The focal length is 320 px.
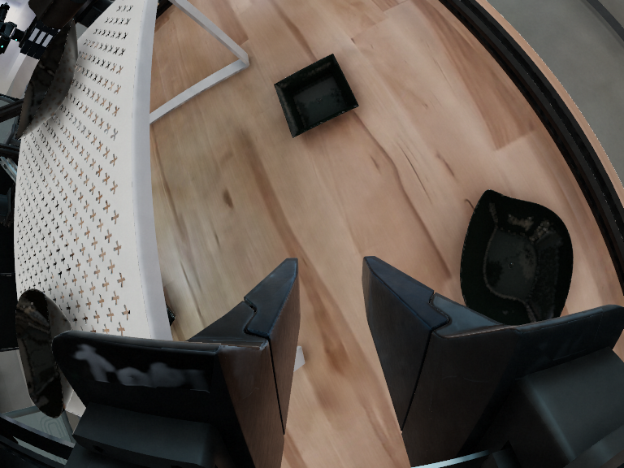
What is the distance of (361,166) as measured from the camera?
25.4cm

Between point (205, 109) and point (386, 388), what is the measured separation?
0.333 metres

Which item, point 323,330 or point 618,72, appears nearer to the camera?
point 323,330

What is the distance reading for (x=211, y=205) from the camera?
309 mm

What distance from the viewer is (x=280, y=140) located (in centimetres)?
28.3

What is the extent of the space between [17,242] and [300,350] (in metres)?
0.291

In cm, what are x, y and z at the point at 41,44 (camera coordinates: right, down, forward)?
(-133.6, -93.5, 95.8)

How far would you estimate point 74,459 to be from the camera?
1.25 inches

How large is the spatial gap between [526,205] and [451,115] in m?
0.094

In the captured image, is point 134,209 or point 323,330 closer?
point 134,209

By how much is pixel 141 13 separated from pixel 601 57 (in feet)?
4.638

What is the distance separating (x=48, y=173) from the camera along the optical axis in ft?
0.607

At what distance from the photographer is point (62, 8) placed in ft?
0.880

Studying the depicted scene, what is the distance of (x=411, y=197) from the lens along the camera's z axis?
0.778ft

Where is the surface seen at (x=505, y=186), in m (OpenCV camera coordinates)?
(0.147, -0.036, 0.209)

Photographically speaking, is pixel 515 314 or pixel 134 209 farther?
pixel 515 314

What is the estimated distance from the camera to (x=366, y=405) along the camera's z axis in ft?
0.781
